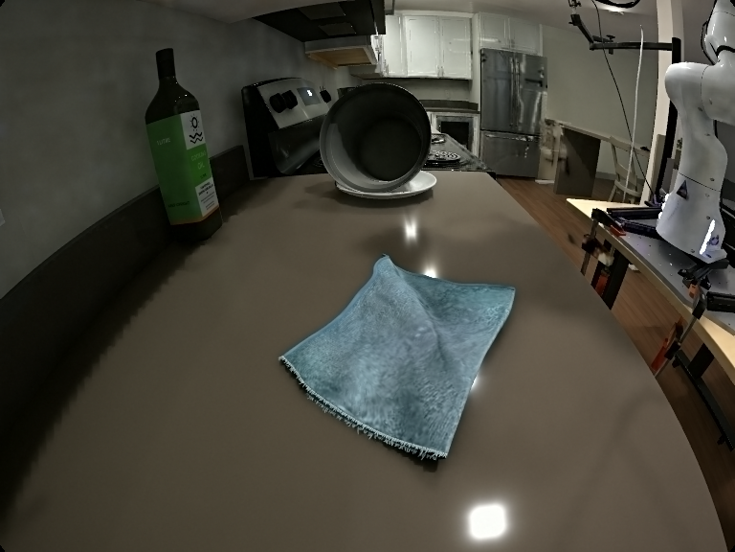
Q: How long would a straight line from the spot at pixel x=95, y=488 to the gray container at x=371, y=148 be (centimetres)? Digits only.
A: 71.1
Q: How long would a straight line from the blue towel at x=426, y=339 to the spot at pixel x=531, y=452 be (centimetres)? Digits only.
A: 12.2
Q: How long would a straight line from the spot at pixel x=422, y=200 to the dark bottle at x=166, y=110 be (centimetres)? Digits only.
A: 45.8
